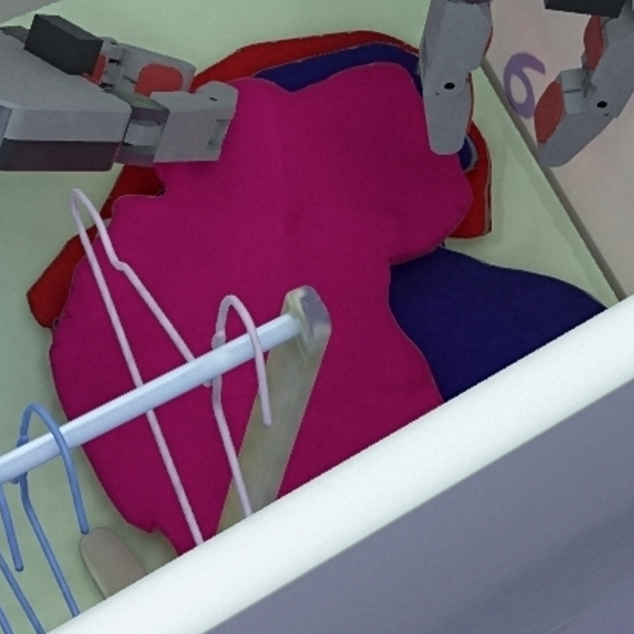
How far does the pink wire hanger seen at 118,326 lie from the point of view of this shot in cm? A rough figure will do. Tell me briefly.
Close to 150cm.
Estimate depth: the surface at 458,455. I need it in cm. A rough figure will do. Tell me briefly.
About 67cm from the camera.
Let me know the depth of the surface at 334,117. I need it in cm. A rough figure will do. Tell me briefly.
Depth: 177cm.
